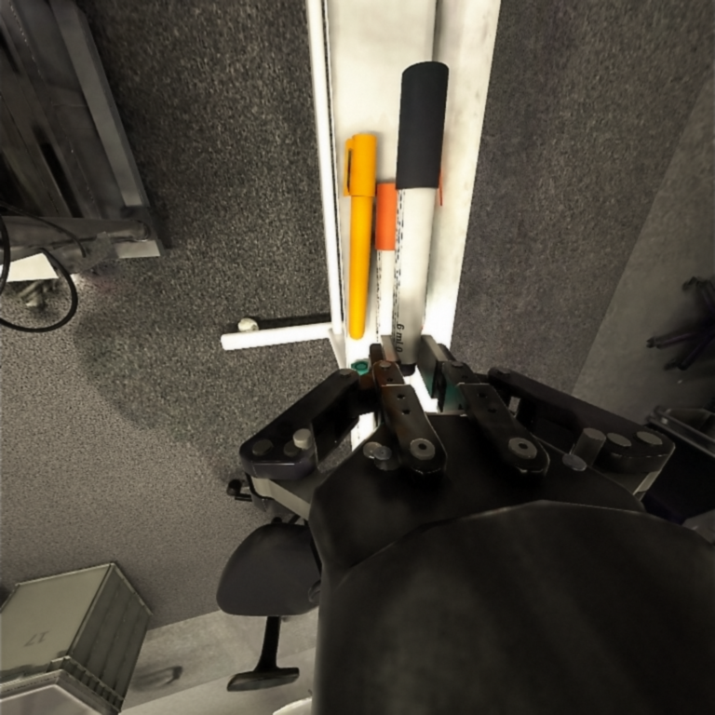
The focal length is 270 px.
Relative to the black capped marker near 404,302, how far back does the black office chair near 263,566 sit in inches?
29.9 inches
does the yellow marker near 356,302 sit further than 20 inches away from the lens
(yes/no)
no
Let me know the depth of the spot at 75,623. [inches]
46.2 inches
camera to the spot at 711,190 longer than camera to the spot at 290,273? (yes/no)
yes
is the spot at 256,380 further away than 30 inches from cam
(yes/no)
yes
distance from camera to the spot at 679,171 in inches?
43.5 inches
